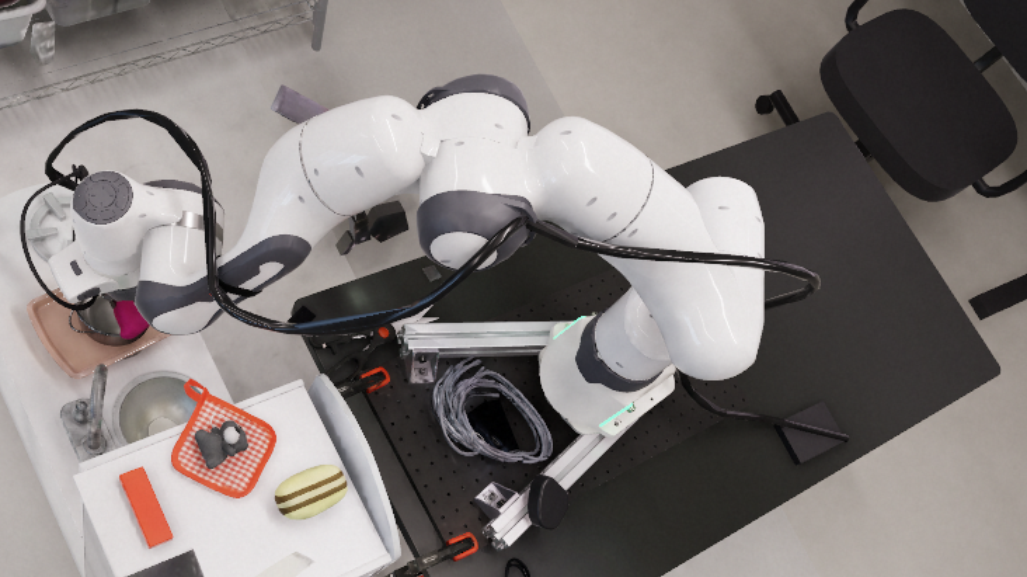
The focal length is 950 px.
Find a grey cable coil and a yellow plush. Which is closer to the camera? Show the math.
Grey cable coil: at (491, 419), depth ≈ 138.6 cm
Yellow plush: at (306, 486), depth ≈ 111.3 cm
Depths: 111.3 < 138.6
Answer: yellow plush
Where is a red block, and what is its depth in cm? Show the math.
Pixel: (148, 500)
Edges: (130, 470), (161, 544)
Apparent span = sqrt((161 - 130)^2 + (544 - 470)^2) = 80 px
True span ≈ 9.3 cm
Depth = focal length * true span / apparent span = 950 * 9.3 / 80 = 110.4 cm
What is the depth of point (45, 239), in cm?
155.9
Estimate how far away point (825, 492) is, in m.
2.472
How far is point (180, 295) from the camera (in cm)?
110.7
